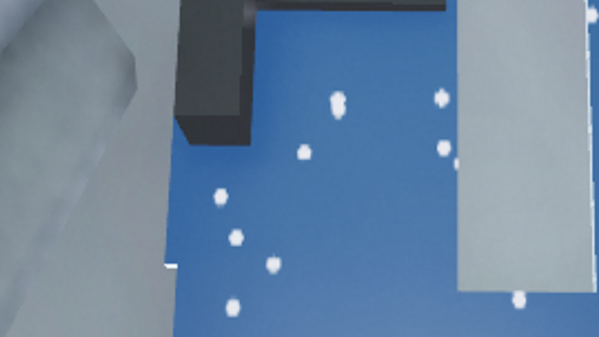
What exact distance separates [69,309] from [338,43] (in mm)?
31

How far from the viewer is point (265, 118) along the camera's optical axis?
0.113m

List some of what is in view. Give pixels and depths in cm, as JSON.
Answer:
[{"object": "blue circuit board", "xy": [307, 160], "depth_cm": 11.1}]

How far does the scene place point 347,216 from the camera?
11.0 centimetres

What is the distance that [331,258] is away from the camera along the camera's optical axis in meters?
0.109

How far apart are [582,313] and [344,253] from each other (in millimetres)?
20

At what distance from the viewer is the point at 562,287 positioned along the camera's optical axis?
0.361 ft

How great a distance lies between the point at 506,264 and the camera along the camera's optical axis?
11.1cm

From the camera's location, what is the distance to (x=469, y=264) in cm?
11.1

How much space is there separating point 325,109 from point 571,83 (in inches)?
0.84

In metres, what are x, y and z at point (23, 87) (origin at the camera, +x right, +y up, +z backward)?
(-0.019, 0.006, -0.096)

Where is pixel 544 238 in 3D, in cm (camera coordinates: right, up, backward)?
(2.0, -0.6, -11.1)

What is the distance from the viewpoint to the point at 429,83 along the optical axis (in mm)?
112

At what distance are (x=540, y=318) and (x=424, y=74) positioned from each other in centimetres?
2.3

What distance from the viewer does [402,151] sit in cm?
11.1
